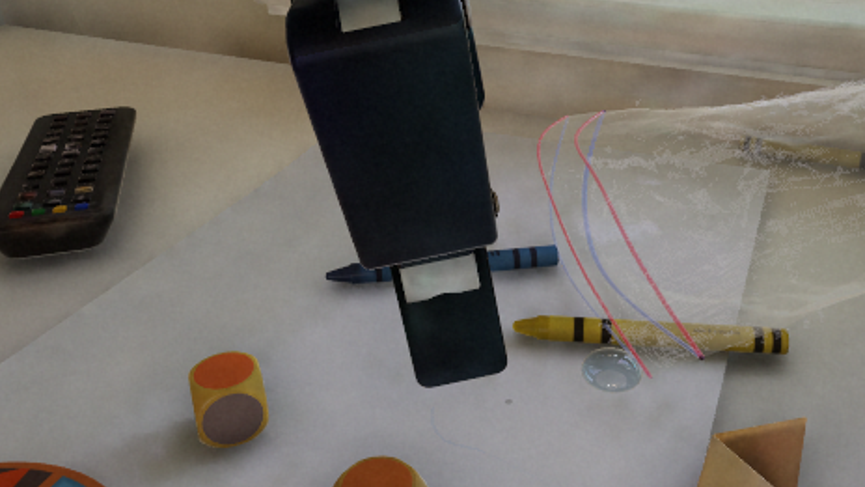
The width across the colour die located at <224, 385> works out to 0.019 m.
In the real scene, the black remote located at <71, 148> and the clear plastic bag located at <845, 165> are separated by 0.330 m, point to point.
